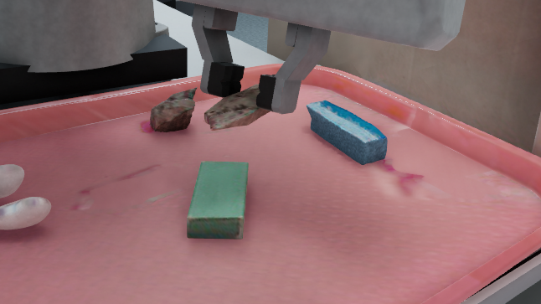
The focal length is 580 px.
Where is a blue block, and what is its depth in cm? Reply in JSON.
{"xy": [330, 116], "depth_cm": 42.1}
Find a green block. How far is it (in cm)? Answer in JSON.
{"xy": [207, 209], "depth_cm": 30.5}
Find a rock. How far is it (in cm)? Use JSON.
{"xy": [179, 106], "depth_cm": 41.2}
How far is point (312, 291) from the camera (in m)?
0.273
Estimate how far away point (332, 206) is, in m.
0.344
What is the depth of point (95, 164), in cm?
36.5
